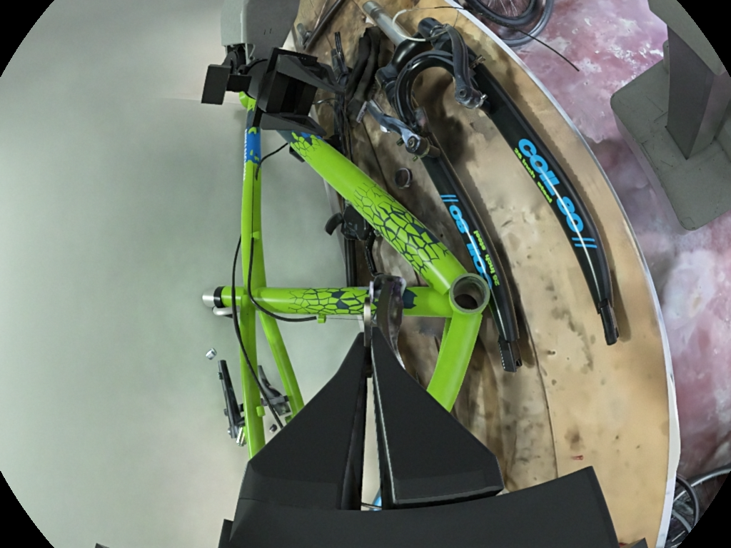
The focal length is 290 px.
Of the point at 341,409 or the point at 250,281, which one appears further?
the point at 250,281

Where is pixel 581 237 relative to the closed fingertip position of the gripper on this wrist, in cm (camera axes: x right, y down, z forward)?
(19.1, -5.9, 8.7)

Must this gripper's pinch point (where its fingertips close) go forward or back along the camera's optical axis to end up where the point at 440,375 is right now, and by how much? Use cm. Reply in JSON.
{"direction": "forward", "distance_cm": 13.5}

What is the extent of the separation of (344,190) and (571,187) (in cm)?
27.8

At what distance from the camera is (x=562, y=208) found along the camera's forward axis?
0.214 meters

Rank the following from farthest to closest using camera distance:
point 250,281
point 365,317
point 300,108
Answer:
point 250,281
point 300,108
point 365,317

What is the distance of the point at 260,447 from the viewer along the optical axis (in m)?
0.255

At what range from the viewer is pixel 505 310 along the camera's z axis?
0.278 m

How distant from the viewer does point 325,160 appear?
386 mm

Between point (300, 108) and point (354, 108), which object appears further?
point (354, 108)

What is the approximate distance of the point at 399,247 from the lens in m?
0.334

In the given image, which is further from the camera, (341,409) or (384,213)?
(384,213)

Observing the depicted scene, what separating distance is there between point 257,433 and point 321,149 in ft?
1.259

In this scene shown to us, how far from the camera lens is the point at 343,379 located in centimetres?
7.6

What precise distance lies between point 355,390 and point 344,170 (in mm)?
348

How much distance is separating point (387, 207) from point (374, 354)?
27.6 centimetres

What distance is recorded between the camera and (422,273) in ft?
1.039

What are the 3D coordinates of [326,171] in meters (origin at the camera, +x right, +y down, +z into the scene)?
(-0.056, -0.146, 0.388)

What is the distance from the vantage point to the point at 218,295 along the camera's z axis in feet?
1.224

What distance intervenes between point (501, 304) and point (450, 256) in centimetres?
7.7

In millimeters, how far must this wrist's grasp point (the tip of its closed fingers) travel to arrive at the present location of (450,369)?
168

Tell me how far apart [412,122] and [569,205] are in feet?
0.694

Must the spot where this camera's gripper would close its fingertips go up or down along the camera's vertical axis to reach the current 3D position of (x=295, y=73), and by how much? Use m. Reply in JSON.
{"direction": "up", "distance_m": 0.233}

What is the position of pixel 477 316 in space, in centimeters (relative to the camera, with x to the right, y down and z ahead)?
(11.4, 4.3, 27.5)

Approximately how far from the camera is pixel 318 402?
0.065 meters

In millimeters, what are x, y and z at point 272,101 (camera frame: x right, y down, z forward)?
(-105, -194, 270)

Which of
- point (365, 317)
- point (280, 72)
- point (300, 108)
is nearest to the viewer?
point (365, 317)
